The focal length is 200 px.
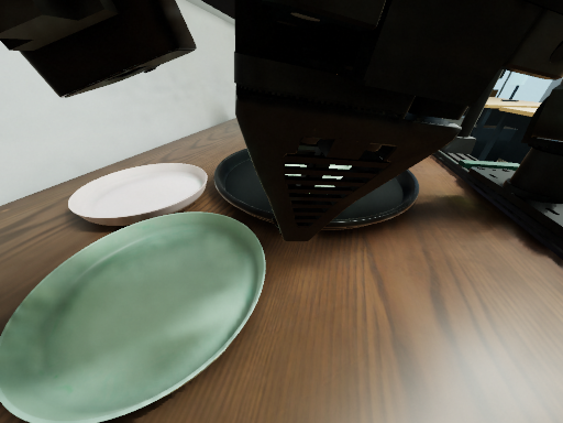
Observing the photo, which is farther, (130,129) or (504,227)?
(130,129)

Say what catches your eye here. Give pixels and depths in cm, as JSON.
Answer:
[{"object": "pale green plate", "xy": [152, 286], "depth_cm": 18.0}]

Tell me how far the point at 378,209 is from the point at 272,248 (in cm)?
17.4

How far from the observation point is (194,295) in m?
0.173

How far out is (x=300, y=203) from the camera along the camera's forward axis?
8.8 centimetres

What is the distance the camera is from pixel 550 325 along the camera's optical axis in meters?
0.159

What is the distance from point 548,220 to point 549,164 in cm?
7.4

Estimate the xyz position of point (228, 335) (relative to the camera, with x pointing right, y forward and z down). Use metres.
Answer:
(-0.040, 0.147, 0.092)

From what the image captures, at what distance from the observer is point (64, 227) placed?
10.13 inches

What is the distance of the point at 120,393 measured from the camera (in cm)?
12.0

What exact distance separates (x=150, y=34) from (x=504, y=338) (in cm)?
27.0

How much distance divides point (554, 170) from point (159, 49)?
1.362ft

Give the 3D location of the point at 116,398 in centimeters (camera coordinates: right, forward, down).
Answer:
(-9.9, 11.8, 11.2)

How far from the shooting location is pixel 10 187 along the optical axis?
1.007 feet

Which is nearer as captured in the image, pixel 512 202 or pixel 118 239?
pixel 118 239

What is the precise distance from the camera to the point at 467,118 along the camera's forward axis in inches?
17.62

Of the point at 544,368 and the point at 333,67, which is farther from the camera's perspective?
the point at 544,368

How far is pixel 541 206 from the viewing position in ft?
0.816
